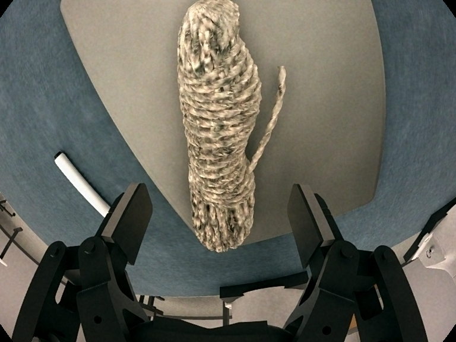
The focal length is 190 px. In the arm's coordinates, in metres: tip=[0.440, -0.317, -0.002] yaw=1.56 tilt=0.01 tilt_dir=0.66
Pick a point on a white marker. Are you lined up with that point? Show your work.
White marker: pixel (73, 176)
Spot straight below the gripper: (219, 174)
Error right in the picture ≈ -0.160 m
Error up in the picture ≈ -0.028 m
Picture right, in the arm's axes = (cos(yaw), sin(yaw)) = (cos(1.56), sin(1.56)) = (0.011, 1.000)
Picture up, in the arm's axes = (-sin(yaw), cos(yaw)) = (-1.000, 0.011)
Move = error right * picture right + error up * picture up = -0.160 * (0.011, 1.000) + (-0.028) * (-1.000, 0.011) = (0.026, -0.160) m
New position = tip + move = (0.440, -0.317) + (0.026, -0.160) = (0.466, -0.477) m
Distance to move = sqrt(0.026^2 + (-0.160)^2) = 0.162 m
Lined up (within 0.02 m)? 0.162 >= 0.02, so no
